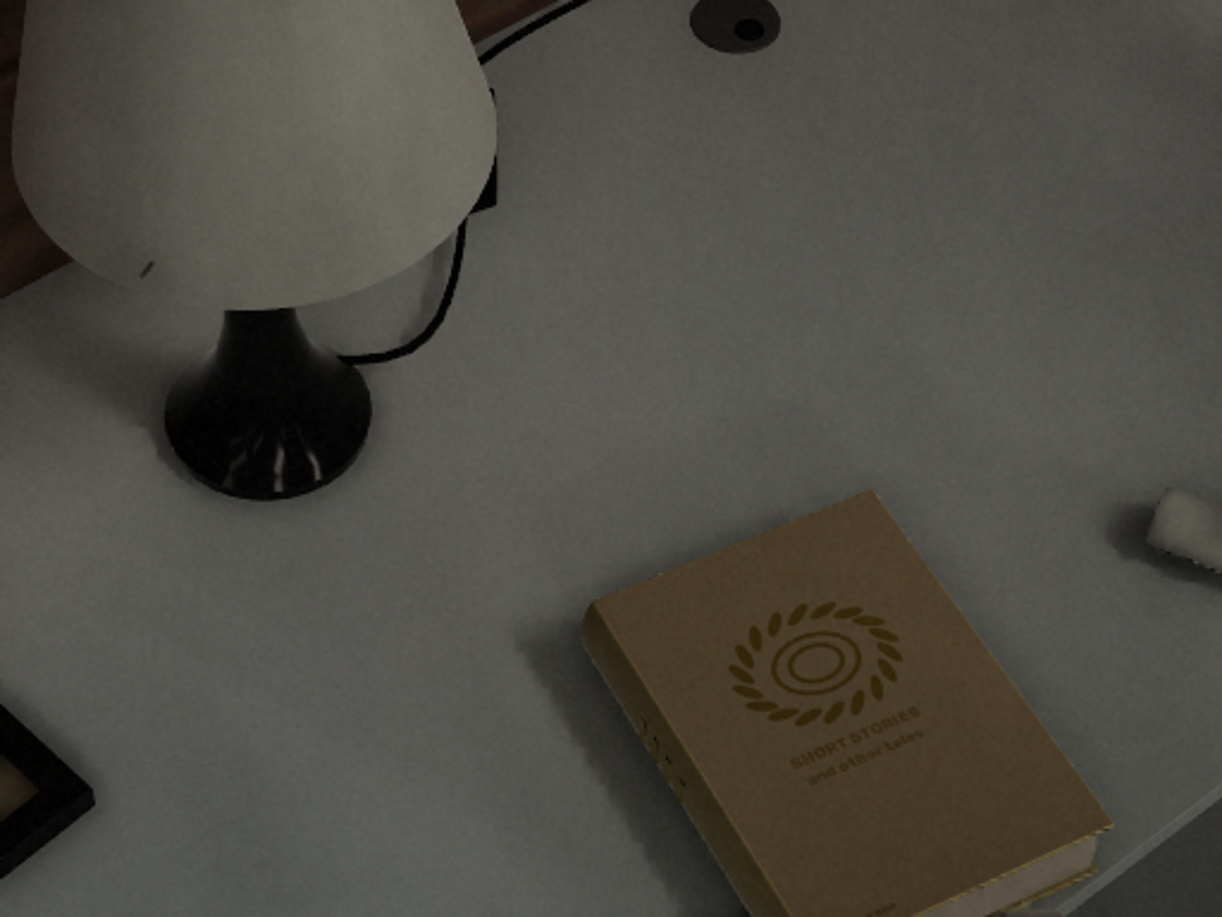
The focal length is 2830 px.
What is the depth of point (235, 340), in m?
1.38
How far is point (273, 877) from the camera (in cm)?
129.0
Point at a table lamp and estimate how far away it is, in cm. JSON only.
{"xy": [187, 173], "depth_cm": 120.0}
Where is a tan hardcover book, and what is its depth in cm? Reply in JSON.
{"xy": [846, 794], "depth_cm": 127.9}
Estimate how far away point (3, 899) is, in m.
1.28
